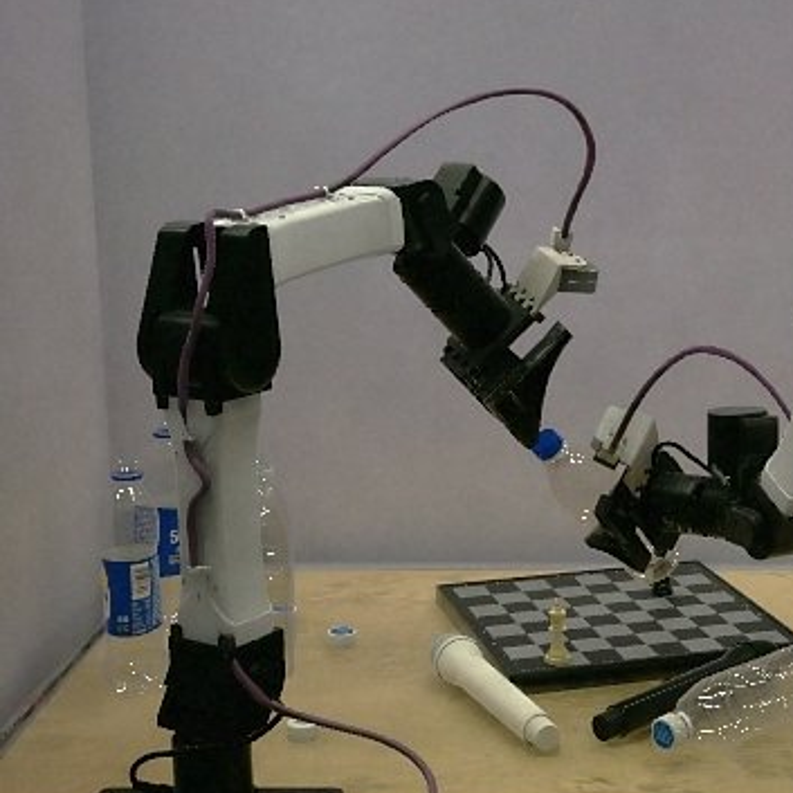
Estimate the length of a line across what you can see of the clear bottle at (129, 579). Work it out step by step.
Actual size: about 23.2 cm
Opposite edges: (122, 458), (137, 696)
Size in the image = sqrt((137 - 122)^2 + (696 - 458)^2) = 238 px
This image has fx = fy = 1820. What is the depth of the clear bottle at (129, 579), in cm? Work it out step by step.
Distance = focal length * actual size / size in the image = 1820 * 23.2 / 238 = 177.4 cm
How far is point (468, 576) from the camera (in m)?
2.16
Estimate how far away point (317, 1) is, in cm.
210.4
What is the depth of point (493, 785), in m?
1.56
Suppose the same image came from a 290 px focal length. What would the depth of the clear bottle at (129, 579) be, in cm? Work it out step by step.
Distance = focal length * actual size / size in the image = 290 * 23.2 / 238 = 28.3 cm
